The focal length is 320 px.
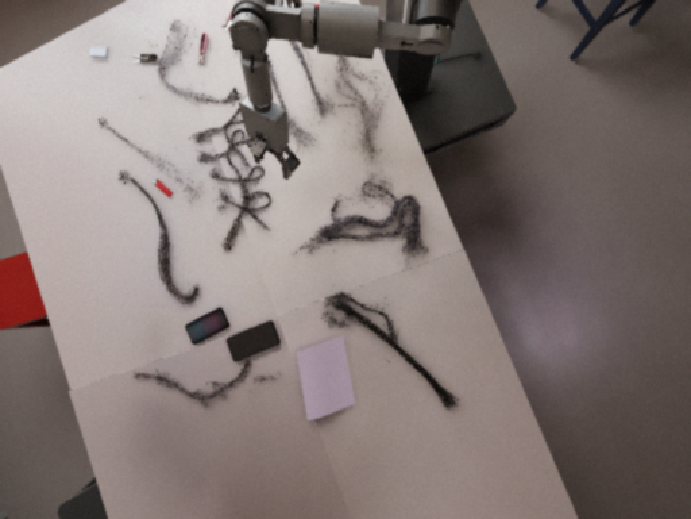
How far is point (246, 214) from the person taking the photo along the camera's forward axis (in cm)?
100.6

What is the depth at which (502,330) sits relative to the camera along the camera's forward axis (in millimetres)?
1609

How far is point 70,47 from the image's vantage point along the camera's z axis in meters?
1.107

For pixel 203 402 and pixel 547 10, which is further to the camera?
pixel 547 10

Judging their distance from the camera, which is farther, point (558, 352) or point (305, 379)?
point (558, 352)

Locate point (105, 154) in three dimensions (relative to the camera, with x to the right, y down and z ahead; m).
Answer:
(-0.814, -0.355, 1.076)

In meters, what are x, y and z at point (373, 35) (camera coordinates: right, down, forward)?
(0.044, -0.352, 0.500)

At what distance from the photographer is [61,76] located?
43.52 inches

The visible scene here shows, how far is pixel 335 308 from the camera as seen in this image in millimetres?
961

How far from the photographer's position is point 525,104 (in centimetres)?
164.6

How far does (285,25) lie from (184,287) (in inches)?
32.13

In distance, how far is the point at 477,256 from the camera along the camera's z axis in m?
1.637

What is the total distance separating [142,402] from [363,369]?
2.371 feet

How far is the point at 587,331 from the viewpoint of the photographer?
157.0cm

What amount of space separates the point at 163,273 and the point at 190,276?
0.083m

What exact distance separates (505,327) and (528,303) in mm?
168

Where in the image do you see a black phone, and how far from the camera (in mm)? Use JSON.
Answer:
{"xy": [270, 338], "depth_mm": 975}

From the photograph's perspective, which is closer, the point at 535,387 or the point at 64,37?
the point at 64,37
